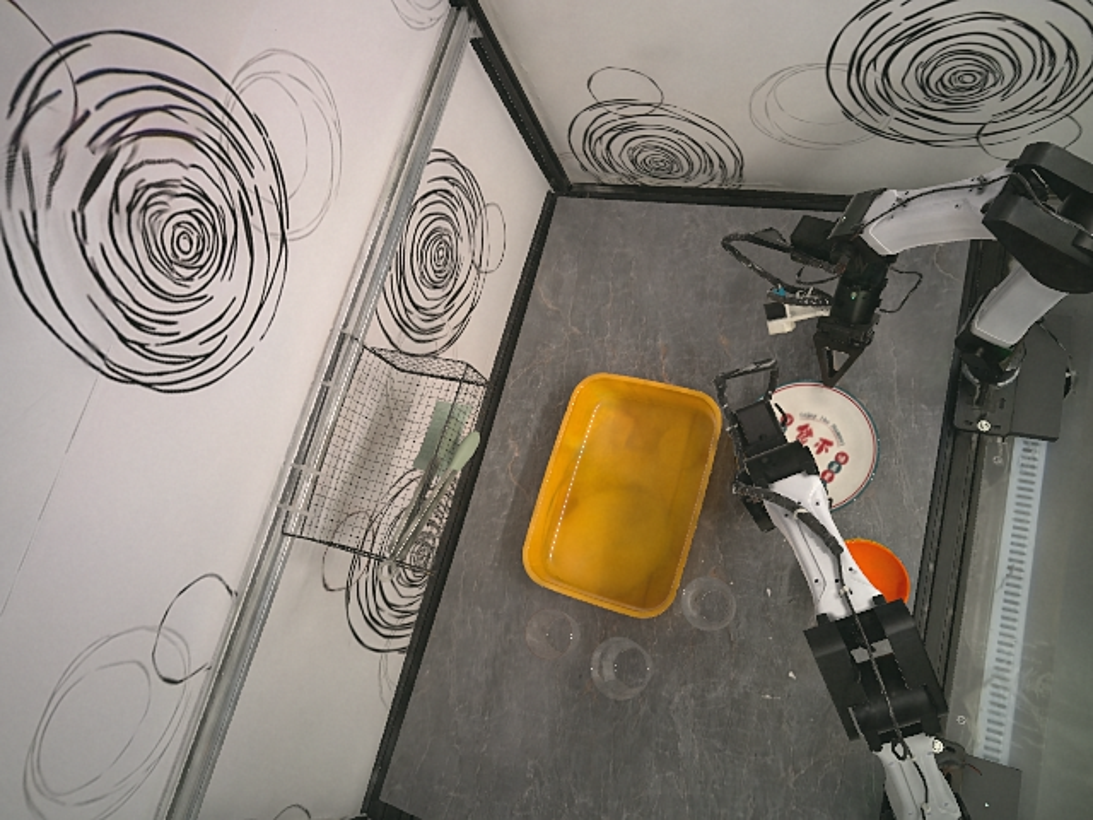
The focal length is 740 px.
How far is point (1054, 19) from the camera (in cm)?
85.4
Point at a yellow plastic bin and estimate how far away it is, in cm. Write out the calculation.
Location: (641, 436)
Endpoints: (590, 602), (655, 380)
Apparent span = √((655 − 590)² + (602 − 380)²) = 231 px
Physical span ≈ 35.7 cm
Distance from the camera = focal length × physical span / apparent span = 740 × 35.7 / 231 = 114.4 cm
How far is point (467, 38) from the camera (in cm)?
106.4
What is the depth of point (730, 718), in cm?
104.5
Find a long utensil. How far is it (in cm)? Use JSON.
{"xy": [468, 445], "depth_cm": 91.8}
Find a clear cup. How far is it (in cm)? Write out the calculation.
Location: (554, 632)
Endpoints: (524, 633), (580, 633)
Apparent span = 580 − 524 = 56 px
Physical span ≈ 8.4 cm
Distance from the camera = focal length × physical span / apparent span = 740 × 8.4 / 56 = 111.0 cm
